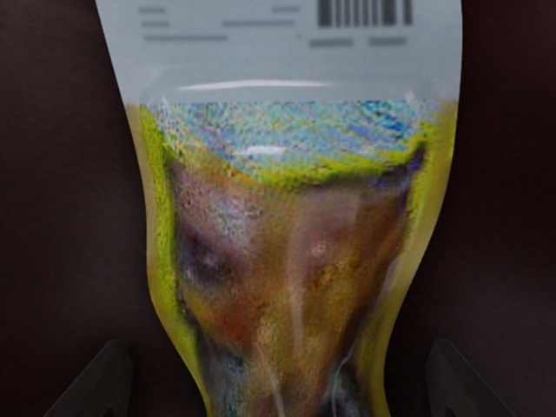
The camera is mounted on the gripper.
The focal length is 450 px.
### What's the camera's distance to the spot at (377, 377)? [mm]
About 114mm.

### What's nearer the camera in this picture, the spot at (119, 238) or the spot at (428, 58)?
The spot at (428, 58) is closer.

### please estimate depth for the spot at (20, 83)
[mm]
I'd say 111mm.

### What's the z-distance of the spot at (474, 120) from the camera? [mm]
Around 111mm.

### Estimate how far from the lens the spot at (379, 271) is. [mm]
It's 112mm away.

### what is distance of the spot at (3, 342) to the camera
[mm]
Maybe 124mm.

